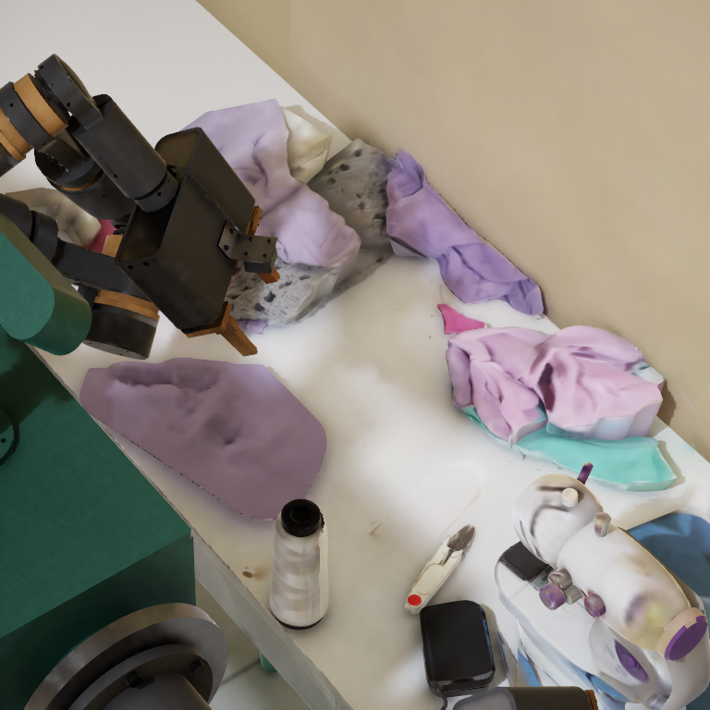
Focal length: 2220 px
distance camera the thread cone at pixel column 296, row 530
Depth: 1.88 metres.
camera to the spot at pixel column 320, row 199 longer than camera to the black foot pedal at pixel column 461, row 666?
yes
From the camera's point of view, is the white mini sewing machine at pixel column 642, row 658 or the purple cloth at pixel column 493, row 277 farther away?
The purple cloth is deeper.
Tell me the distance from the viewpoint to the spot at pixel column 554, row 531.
Roughly 1.82 metres from the viewpoint.
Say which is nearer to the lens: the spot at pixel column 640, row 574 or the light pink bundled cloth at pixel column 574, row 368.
The spot at pixel column 640, row 574 is closer to the camera.
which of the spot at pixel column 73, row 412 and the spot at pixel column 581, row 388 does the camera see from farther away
Farther: the spot at pixel column 581, row 388
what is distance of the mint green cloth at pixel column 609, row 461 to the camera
Roughly 2.10 metres from the viewpoint.
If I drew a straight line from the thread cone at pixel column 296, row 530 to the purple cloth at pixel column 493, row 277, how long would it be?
Around 0.49 metres.
